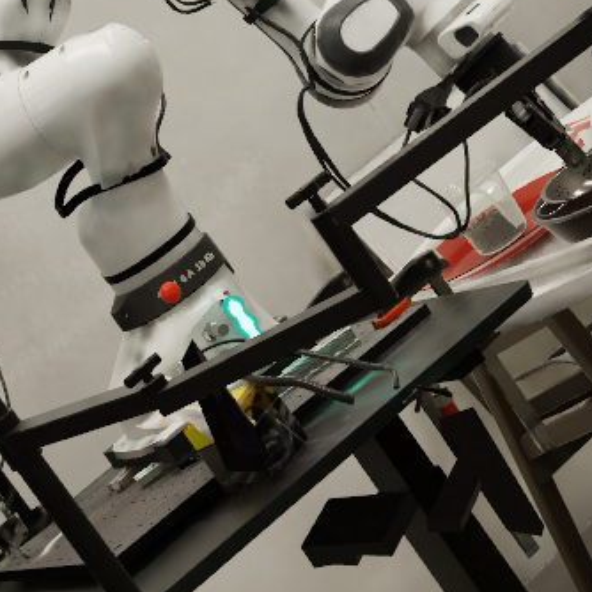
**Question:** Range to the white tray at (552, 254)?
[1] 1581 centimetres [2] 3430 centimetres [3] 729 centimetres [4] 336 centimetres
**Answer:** 4

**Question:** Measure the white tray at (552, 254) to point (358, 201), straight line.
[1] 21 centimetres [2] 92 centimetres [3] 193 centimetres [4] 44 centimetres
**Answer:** 2

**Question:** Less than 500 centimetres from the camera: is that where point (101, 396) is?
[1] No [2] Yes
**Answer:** 2

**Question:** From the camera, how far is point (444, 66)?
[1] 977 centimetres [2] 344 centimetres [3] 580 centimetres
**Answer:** 2

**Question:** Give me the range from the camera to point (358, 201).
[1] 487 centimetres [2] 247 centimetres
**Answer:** 2

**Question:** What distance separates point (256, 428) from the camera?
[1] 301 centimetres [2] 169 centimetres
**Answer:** 1

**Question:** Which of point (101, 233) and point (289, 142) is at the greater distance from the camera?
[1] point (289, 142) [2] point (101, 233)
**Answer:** 1

